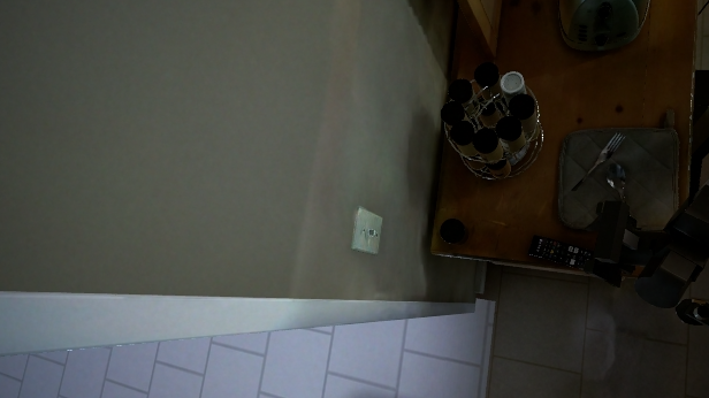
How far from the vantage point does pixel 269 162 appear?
0.529 m

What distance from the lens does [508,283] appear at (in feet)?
6.031

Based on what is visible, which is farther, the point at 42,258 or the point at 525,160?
the point at 525,160

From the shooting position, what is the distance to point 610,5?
883mm

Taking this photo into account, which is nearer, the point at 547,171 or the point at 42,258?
the point at 42,258

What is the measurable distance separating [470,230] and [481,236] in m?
0.029

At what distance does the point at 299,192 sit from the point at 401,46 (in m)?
0.419

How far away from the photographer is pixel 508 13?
112.9 centimetres

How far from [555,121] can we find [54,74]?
38.15 inches

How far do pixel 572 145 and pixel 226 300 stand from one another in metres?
0.822

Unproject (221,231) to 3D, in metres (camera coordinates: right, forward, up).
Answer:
(-0.130, 0.466, -0.032)

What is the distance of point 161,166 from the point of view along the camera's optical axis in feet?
1.285

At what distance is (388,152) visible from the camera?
86.0 cm

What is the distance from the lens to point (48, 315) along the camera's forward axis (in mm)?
308

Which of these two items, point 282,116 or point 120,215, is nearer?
point 120,215

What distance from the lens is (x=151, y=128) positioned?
1.243 feet

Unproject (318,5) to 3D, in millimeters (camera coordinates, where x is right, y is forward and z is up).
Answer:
(-45, 594, 243)
